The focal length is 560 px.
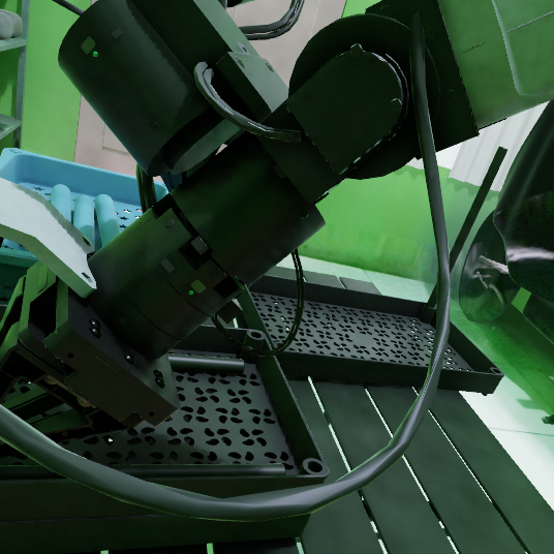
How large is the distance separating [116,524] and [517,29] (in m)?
0.291

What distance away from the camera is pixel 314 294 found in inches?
26.91

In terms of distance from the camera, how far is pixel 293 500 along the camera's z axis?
0.126 metres

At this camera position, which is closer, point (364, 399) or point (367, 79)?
point (367, 79)

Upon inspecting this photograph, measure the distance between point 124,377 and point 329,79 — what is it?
14.0 centimetres

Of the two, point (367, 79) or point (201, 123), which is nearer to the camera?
point (367, 79)

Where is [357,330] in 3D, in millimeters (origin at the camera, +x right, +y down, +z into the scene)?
(96, 65, 648)

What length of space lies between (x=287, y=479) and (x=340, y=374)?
22.8cm

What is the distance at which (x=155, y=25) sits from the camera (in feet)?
0.793

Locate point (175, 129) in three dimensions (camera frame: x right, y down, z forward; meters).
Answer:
(-0.041, -0.060, 0.241)

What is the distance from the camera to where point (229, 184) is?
24.4 centimetres

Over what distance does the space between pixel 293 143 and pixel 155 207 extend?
0.082 m

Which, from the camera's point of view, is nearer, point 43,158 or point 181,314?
point 181,314

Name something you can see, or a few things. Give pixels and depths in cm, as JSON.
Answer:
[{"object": "long dark rod", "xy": [189, 360], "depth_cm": 42.2}]

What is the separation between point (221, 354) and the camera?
0.462 m

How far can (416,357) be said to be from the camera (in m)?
0.628

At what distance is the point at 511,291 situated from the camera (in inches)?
78.16

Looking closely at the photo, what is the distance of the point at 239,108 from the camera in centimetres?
25.0
